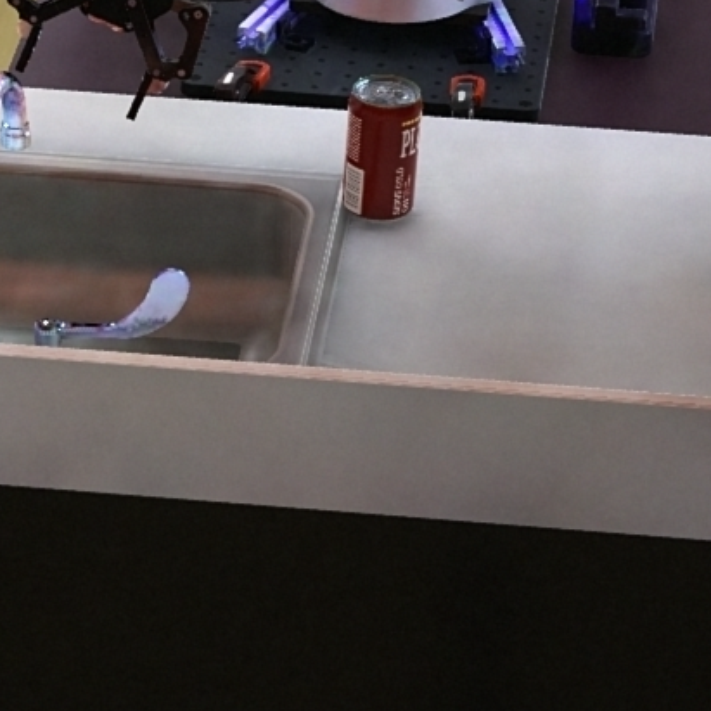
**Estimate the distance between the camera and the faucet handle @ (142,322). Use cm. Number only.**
350

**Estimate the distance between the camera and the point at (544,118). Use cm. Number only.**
408

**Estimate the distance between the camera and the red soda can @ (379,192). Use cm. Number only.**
377

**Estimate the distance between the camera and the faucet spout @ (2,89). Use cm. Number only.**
345

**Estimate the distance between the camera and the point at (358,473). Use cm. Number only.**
340

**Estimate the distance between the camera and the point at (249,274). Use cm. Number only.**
387

